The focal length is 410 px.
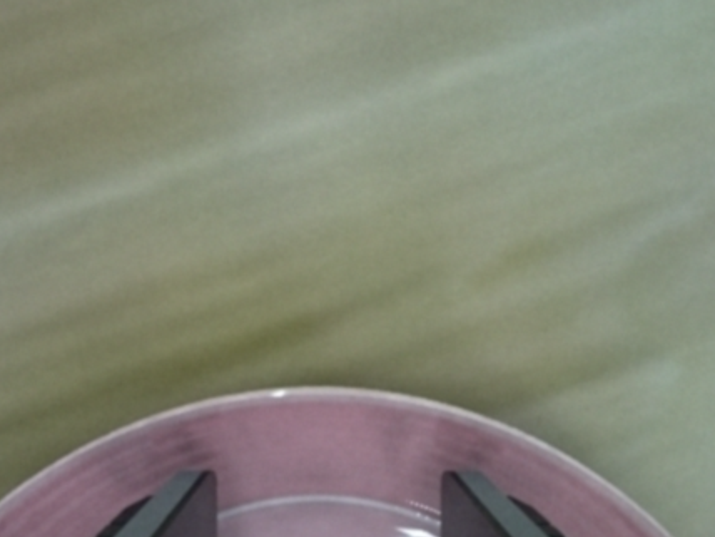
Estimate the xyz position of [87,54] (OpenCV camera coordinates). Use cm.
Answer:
(-6.9, -5.3, 10.6)

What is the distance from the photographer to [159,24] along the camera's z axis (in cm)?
10.9

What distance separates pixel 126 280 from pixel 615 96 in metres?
0.133

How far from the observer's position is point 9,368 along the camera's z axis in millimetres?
94

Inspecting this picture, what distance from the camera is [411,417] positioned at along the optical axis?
8.1cm

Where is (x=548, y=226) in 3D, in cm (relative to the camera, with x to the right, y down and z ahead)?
(4.8, -0.9, 11.2)

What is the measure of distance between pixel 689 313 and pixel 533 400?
45 mm

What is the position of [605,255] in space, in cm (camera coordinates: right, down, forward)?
(6.2, -0.2, 11.2)

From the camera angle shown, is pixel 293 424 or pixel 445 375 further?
pixel 445 375

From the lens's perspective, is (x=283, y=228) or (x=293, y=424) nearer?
(x=293, y=424)

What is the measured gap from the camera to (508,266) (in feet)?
0.358

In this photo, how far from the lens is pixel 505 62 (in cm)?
11.6

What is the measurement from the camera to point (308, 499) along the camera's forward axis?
9.0cm

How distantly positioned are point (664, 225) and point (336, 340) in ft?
0.289

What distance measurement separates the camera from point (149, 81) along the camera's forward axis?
107 millimetres

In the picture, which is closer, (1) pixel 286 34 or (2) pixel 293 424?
(2) pixel 293 424

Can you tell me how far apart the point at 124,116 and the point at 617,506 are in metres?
0.140

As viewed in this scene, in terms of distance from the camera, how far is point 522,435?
0.258 feet

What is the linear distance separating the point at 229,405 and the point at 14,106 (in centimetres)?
9.5

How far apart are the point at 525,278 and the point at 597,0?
7.4cm

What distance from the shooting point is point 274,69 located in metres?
0.110
